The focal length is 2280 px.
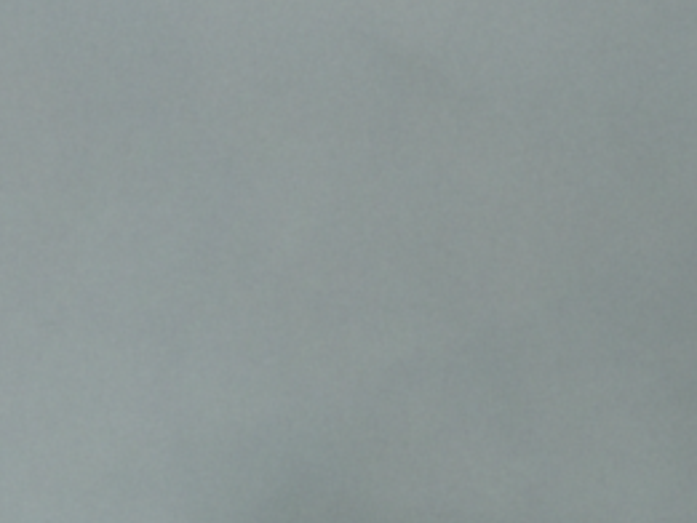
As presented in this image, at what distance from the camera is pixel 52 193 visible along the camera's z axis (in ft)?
0.449

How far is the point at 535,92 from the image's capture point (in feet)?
0.446

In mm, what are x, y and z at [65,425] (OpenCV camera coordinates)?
(-17, 10, 137)

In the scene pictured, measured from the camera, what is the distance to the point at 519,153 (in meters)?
0.136

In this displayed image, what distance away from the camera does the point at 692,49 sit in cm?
13.6

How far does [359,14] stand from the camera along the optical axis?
137 millimetres

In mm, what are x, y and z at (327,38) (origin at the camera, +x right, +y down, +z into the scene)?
(-1, -13, 137)

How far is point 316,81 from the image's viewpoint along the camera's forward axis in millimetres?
136

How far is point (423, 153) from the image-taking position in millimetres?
136

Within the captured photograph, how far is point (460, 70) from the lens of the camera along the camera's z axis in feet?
0.447

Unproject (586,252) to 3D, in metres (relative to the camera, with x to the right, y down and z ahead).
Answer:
(0.014, -0.001, 0.136)

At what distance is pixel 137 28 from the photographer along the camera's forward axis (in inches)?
5.39
